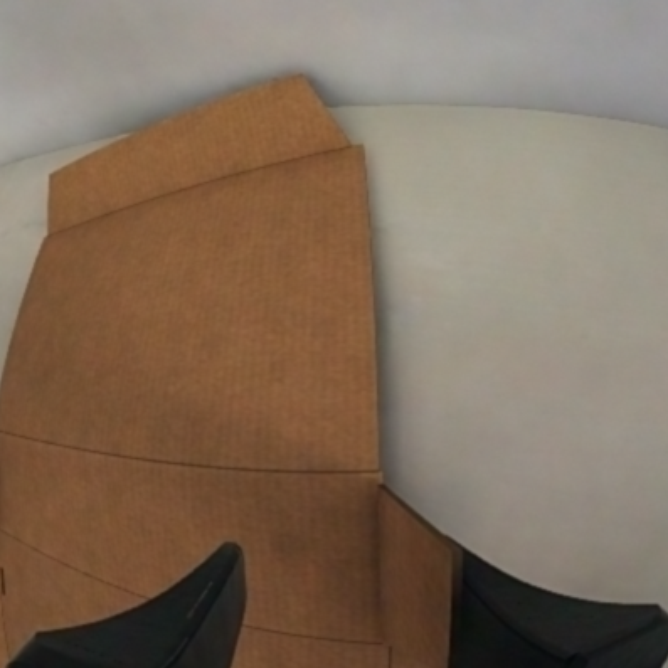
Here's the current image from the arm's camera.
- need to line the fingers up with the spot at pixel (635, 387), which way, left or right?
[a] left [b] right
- [b] right
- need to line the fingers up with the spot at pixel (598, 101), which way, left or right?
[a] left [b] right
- [b] right
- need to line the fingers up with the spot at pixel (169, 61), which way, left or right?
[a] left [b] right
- [a] left
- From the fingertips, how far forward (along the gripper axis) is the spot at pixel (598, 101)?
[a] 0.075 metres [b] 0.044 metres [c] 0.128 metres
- [a] 0.075 metres
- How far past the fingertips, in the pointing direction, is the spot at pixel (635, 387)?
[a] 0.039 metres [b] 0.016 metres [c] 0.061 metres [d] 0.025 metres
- [a] 0.039 metres
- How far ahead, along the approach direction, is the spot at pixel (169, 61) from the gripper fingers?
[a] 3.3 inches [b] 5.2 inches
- [b] 5.2 inches
